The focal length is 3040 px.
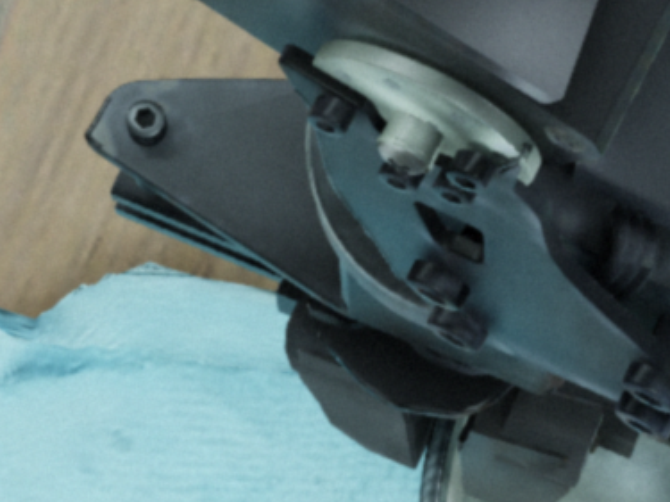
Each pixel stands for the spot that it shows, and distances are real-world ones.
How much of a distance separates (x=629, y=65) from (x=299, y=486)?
10.32 inches

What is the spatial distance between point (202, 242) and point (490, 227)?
0.417ft

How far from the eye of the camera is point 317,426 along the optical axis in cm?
51.1

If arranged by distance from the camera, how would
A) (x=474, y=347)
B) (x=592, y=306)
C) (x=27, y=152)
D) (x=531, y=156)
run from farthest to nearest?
(x=27, y=152), (x=474, y=347), (x=592, y=306), (x=531, y=156)

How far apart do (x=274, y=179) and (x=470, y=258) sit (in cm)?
8.9

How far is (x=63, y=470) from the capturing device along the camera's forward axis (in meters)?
0.499

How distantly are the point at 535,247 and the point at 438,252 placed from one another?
2.0 cm

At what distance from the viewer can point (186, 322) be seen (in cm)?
51.1

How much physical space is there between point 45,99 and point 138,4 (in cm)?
2.4

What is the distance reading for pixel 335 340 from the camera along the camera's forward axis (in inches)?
14.89

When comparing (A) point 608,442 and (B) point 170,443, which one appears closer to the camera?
(A) point 608,442

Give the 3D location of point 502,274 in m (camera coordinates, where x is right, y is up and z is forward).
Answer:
(0.016, -0.002, 0.288)

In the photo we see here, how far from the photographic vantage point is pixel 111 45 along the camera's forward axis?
0.543 metres

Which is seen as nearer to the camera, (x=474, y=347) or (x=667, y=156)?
(x=667, y=156)

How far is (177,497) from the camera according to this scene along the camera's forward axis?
507mm

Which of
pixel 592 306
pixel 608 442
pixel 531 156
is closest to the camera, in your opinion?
pixel 531 156

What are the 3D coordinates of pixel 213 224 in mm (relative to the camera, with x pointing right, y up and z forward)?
(-15, 3, 374)

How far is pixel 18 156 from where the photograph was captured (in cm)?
53.7

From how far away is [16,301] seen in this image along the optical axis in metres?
0.529

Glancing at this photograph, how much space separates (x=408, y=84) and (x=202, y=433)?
26.1cm

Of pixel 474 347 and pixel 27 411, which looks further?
pixel 27 411

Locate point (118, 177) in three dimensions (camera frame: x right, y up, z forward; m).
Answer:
(-0.028, 0.009, 0.394)

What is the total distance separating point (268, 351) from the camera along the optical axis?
0.516m
